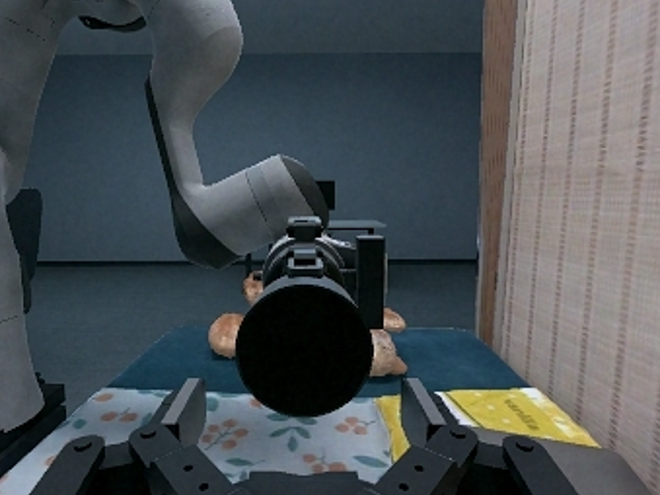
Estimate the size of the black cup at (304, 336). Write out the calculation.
Physical span ≈ 8.1 cm
Endpoints: (304, 277), (304, 417)
Apparent span = 417 − 277 = 140 px
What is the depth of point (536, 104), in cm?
78.7
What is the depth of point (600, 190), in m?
0.64
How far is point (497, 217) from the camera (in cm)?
91.4
